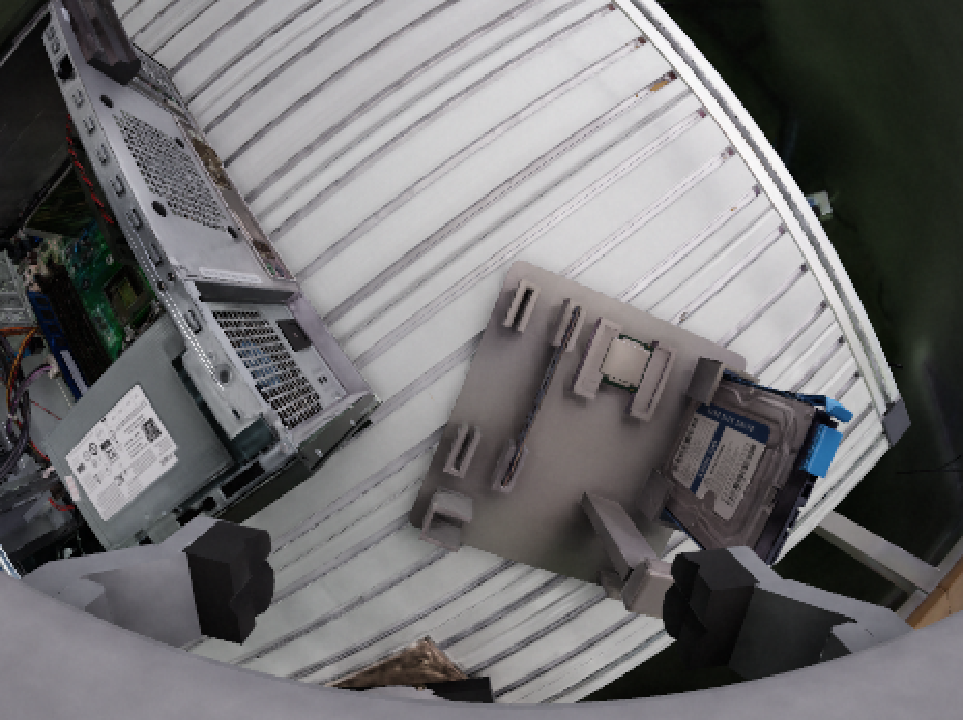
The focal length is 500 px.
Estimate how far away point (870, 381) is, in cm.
36.1
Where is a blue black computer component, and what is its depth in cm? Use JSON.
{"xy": [742, 462], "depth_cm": 25.6}
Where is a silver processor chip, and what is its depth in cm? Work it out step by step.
Location: (630, 369)
Endpoints: (616, 386), (634, 339)
Size in the image = √((634 - 616)² + (386 - 339)²) = 50 px
Actual size ≈ 3.7 cm
Distance from the camera = focal length × actual size / size in the image = 500 × 3.7 / 50 = 37.0 cm
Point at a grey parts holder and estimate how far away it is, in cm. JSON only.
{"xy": [603, 497], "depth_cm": 36.3}
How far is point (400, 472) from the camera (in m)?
0.37
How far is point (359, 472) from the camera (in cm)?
37.3
